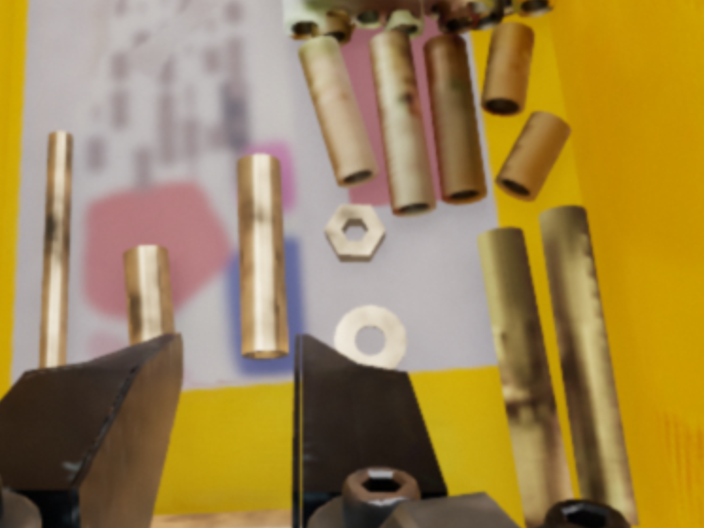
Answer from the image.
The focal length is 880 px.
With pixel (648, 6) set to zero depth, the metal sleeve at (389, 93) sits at 4 cm.
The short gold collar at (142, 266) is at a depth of 16 cm.
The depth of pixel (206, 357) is 16 cm.
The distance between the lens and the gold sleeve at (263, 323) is 15 cm.
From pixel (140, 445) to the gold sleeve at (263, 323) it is 6 cm.
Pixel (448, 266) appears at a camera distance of 16 cm.
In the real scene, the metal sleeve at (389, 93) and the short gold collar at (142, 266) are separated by 6 cm, point to point.
